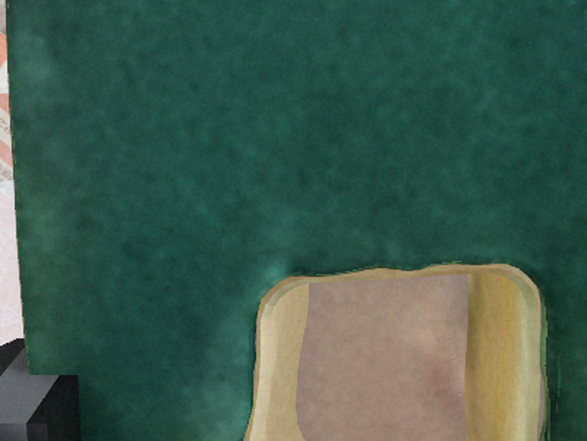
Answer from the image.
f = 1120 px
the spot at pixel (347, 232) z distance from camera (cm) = 9
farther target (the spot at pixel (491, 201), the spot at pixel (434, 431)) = spot at pixel (434, 431)
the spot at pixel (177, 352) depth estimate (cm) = 10
